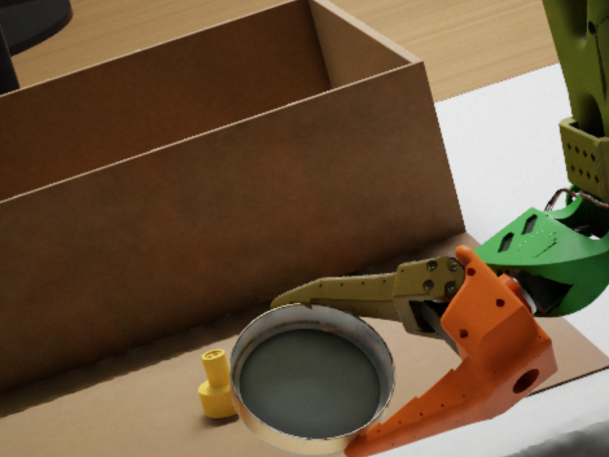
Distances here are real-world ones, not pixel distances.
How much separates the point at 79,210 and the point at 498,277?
32.5cm

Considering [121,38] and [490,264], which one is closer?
[490,264]

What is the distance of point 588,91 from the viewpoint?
116.8 cm

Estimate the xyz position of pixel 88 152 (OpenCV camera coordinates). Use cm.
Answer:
(-13.3, -4.7, 162.8)

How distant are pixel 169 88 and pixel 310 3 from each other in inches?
4.05

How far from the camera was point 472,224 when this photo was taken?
1493 mm

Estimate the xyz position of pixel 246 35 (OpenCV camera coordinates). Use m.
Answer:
(-0.036, -0.120, 1.637)

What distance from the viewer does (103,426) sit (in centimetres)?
135.1

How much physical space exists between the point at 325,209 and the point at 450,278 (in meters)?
0.29

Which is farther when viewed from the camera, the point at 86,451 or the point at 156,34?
the point at 156,34

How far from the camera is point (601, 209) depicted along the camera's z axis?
1182 millimetres

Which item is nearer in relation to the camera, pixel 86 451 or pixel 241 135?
pixel 86 451

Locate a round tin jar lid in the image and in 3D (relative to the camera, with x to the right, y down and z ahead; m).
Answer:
(303, 351), at (0.000, 0.056, 1.197)

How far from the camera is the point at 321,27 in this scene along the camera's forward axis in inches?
64.21

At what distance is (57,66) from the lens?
2059 mm

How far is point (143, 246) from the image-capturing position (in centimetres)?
142.9

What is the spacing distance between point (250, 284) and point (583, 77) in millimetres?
337

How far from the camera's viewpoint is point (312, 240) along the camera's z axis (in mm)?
1455
